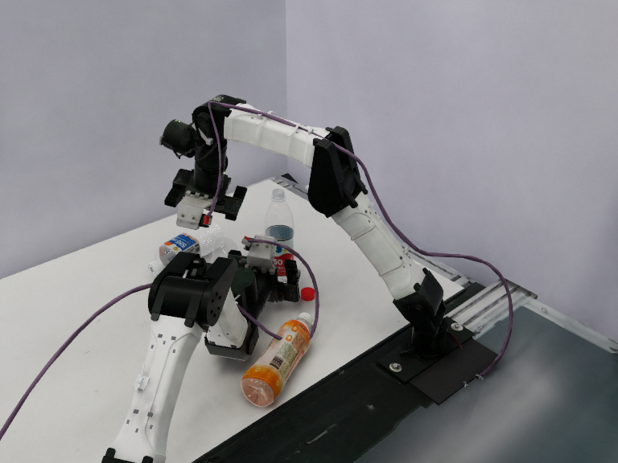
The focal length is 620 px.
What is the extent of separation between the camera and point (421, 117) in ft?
4.583

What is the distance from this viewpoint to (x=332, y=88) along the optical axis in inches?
62.82

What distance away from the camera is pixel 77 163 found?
1425 millimetres

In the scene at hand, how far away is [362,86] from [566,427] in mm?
889

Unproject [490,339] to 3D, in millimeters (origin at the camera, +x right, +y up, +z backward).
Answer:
(352, -210, -1195)

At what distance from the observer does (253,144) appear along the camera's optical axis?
3.541ft

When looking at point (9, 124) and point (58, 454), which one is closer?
point (58, 454)

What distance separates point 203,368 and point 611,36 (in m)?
0.911

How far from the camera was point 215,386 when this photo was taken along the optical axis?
1.103 m

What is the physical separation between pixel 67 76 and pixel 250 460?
0.895m

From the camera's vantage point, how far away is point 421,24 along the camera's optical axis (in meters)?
1.310

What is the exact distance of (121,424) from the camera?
1031mm

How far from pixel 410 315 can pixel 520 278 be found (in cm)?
37.4

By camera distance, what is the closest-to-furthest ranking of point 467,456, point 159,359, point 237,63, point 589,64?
point 159,359 < point 467,456 < point 589,64 < point 237,63

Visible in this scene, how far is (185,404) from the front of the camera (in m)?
1.066

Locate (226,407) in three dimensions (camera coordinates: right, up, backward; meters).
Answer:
(-0.142, -0.304, -1.059)

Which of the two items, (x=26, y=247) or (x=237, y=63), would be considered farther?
(x=237, y=63)
